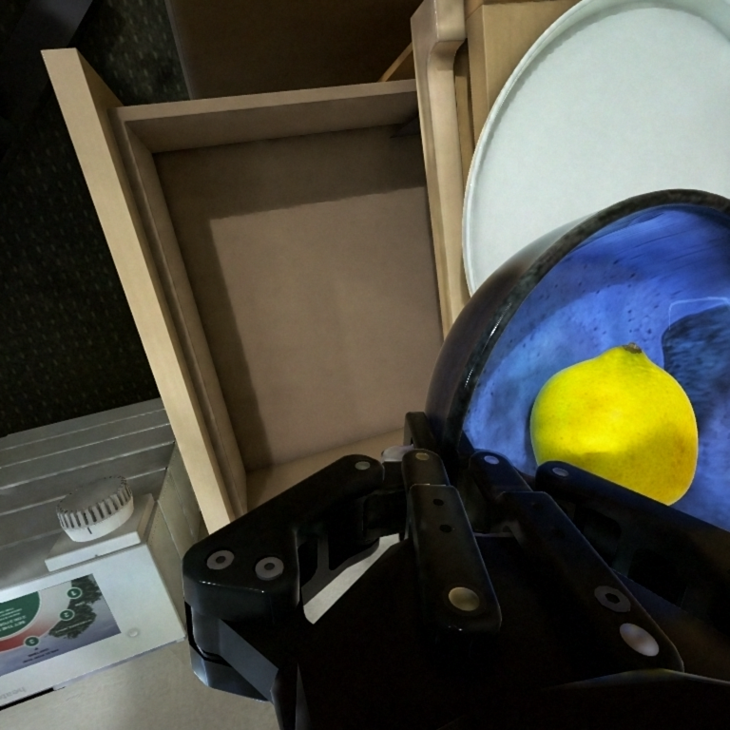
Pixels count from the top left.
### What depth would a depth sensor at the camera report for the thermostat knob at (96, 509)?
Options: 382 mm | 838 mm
382 mm

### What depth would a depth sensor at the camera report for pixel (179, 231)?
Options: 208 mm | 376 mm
376 mm

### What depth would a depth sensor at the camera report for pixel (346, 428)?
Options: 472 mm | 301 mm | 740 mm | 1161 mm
472 mm

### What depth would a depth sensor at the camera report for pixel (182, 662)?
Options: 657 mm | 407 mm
407 mm

